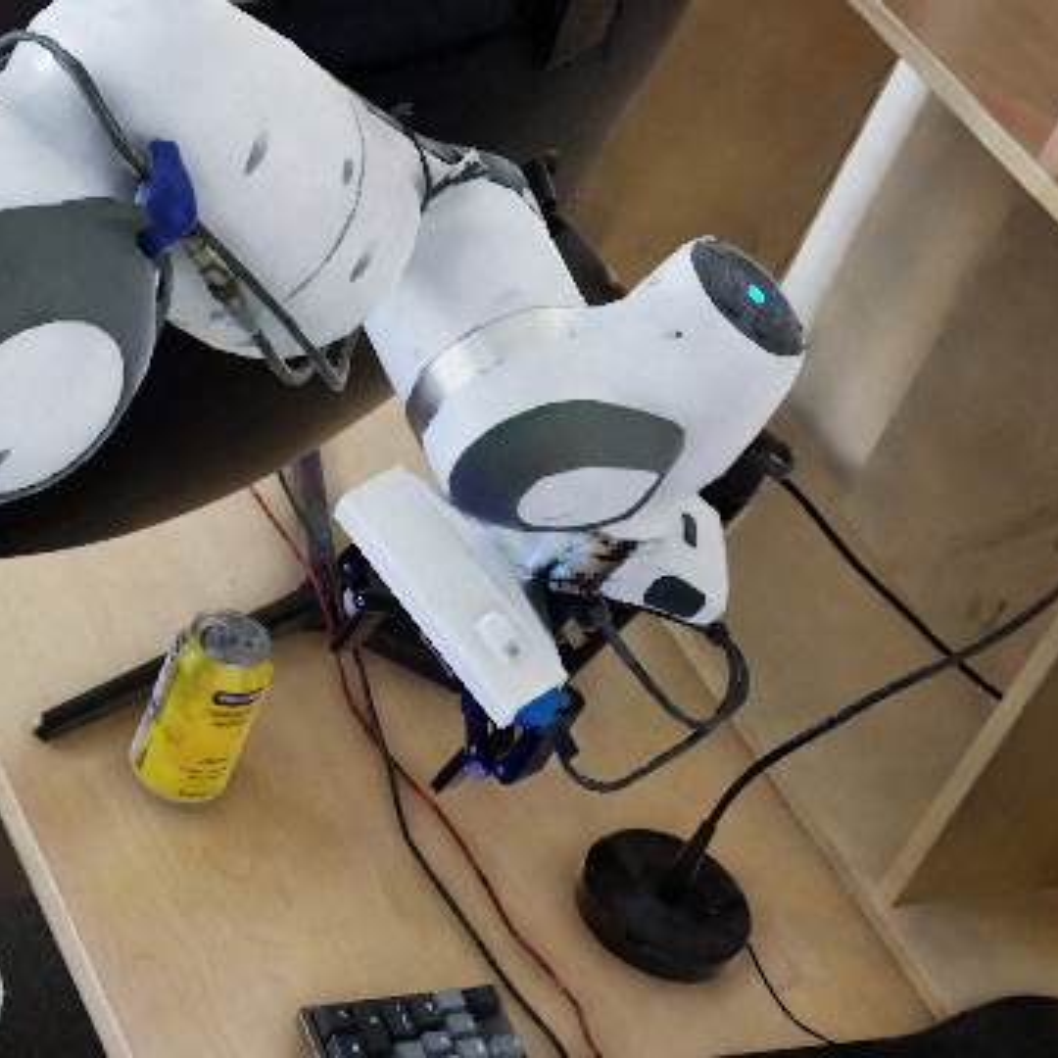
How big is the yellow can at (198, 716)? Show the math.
Physical size ≈ 13.0 cm
Endpoints: (166, 798), (240, 612)
Apparent size = √((240 − 166)² + (798 − 612)²) = 200 px
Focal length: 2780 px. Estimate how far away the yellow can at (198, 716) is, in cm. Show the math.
Depth = focal length × physical size / apparent size = 2780 × 13.0 / 200 = 180.7 cm
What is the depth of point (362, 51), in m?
1.536
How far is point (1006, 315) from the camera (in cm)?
210.6
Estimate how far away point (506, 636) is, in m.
1.291
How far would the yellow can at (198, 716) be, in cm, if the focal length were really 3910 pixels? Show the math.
Depth = focal length × physical size / apparent size = 3910 × 13.0 / 200 = 254.2 cm
